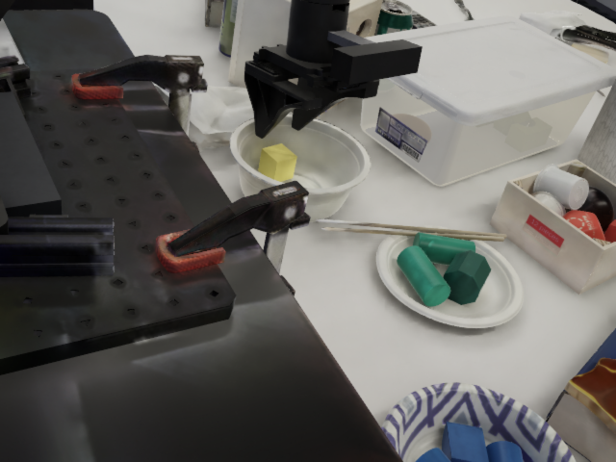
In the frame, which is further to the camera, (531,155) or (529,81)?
(531,155)

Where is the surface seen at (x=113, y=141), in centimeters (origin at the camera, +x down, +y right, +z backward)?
(-6.7, -14.6, -53.3)

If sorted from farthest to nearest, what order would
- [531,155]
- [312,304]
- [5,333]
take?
[531,155]
[312,304]
[5,333]

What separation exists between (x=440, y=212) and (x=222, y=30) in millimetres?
439

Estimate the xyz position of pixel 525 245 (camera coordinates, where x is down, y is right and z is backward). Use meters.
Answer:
(0.017, 0.242, -0.792)

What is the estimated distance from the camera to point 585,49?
1.330m

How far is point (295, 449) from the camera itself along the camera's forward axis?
0.366 metres

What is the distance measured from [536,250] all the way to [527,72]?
0.830 feet

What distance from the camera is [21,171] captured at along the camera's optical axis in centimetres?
45.4

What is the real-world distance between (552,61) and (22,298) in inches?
30.76

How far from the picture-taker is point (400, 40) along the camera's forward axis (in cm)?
67.1

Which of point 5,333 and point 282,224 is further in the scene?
point 282,224

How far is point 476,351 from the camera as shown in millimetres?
656

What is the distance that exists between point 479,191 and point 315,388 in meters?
0.543

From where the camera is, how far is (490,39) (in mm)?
968

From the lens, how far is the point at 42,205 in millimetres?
435

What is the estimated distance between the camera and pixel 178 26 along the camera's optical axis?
3.630 feet
